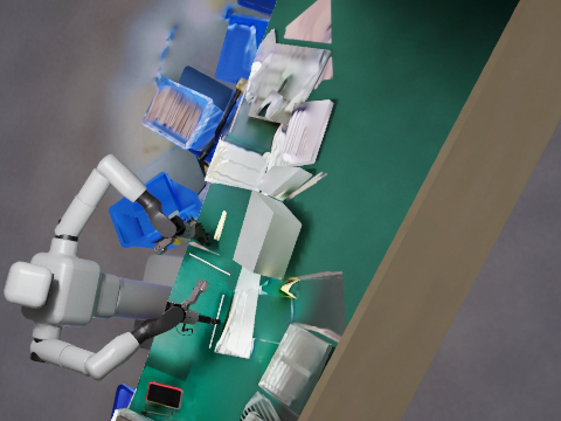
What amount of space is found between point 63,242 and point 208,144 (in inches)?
48.36

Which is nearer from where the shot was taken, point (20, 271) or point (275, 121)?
point (20, 271)

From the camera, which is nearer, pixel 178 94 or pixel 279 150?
pixel 279 150

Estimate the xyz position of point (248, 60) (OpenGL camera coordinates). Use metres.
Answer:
(-0.167, 0.781, -4.128)

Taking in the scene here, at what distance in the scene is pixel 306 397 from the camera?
2.974 m

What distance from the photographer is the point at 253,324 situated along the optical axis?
3.165 m

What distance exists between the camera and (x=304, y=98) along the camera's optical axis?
3243 millimetres

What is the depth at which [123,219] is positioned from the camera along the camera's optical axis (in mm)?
4108

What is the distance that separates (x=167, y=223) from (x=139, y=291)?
0.546 meters

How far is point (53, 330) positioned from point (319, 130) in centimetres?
126.8

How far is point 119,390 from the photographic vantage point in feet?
11.598

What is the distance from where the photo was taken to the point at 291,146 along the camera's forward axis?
317.7 cm

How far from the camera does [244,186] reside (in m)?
3.285

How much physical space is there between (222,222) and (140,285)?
1.532ft

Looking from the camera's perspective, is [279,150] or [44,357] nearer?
[44,357]

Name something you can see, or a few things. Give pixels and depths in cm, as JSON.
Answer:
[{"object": "blue container", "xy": [195, 126], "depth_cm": 388.0}, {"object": "flat white rectangle", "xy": [234, 318], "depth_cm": 320.6}]

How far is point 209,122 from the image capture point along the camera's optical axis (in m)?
3.967

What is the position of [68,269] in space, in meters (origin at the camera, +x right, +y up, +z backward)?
(-0.784, -0.218, -2.962)
